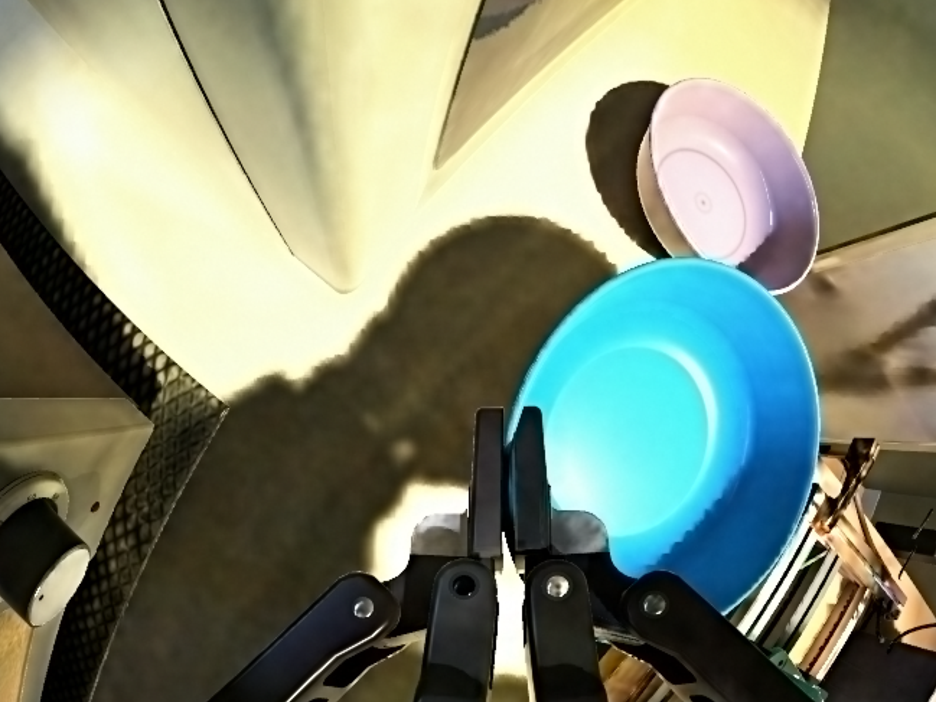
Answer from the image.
- the pink bowl at <711, 201> separation from fingertips: 18.8 cm
